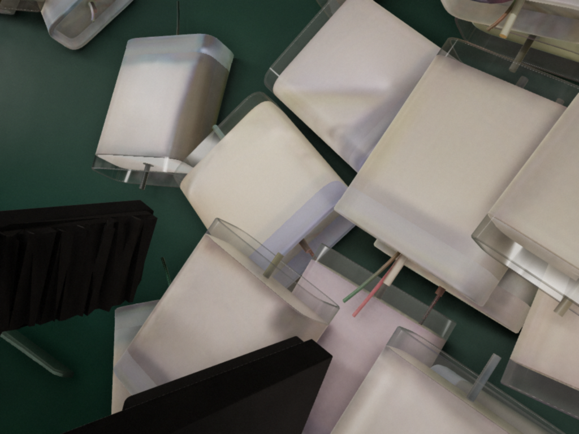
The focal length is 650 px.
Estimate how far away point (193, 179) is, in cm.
20.5
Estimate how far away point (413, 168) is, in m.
0.151
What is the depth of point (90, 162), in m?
0.257
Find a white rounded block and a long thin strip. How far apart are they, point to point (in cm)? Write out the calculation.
White rounded block: at (164, 84), depth ≈ 22.4 cm
Long thin strip: at (42, 355), depth ≈ 23.3 cm
Offset in the image plane ≈ 10.6 cm
Depth offset = 23.3 − 22.4 = 0.9 cm
Total distance = √(offset in the image plane² + depth offset²) = √(10.6² + 0.9²) = 10.6 cm
